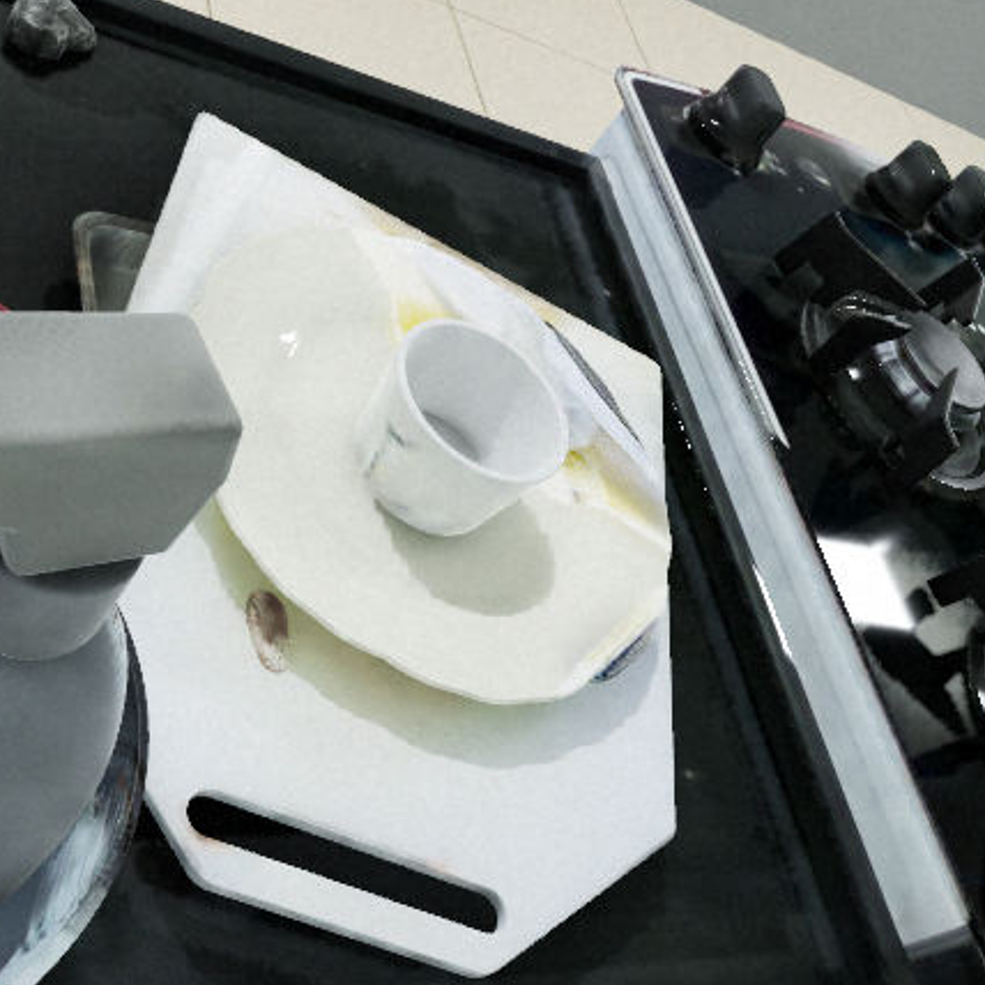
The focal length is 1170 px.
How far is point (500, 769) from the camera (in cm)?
45.0
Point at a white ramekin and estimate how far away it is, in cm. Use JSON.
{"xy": [420, 424], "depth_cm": 44.1}
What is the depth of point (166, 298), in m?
0.49
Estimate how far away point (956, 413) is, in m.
0.70
